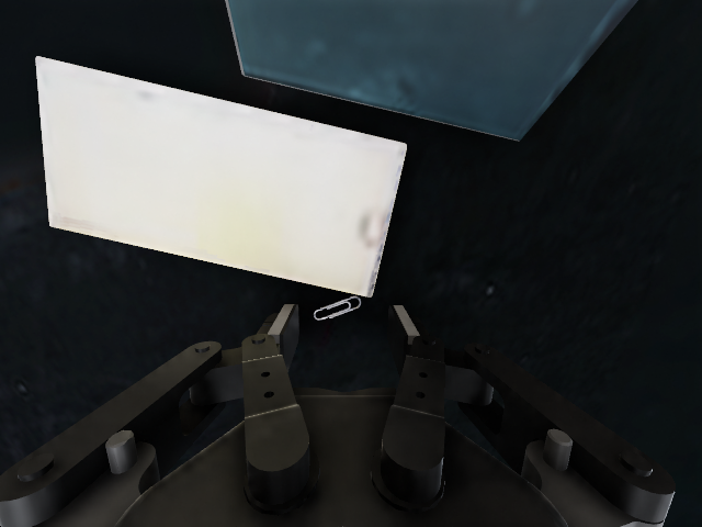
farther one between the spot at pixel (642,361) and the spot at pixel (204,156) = spot at pixel (642,361)
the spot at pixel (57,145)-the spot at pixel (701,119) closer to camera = spot at pixel (57,145)
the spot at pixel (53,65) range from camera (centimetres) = 11
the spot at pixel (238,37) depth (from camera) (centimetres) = 9
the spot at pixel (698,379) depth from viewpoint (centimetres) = 18
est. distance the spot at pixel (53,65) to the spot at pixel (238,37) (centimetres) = 9
